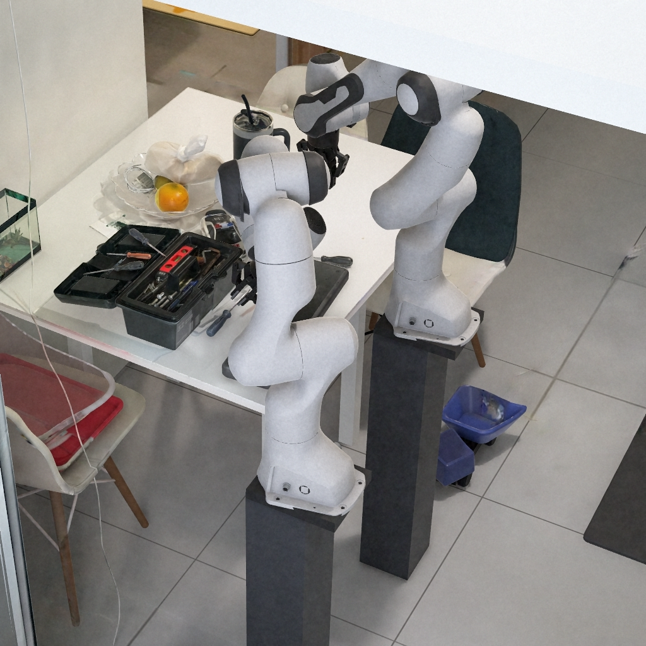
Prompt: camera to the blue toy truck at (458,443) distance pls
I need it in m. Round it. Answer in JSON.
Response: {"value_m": 4.3}

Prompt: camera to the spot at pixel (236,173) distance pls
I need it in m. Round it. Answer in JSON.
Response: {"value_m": 2.9}

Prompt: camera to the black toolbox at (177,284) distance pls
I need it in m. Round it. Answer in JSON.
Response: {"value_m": 3.5}

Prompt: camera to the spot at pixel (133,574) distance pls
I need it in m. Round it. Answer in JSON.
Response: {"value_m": 4.1}

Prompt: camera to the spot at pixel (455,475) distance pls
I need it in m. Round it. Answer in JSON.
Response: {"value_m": 4.3}

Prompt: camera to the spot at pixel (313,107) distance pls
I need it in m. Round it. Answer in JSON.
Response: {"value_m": 3.4}

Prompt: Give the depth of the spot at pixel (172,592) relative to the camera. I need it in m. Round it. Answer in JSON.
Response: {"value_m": 4.0}

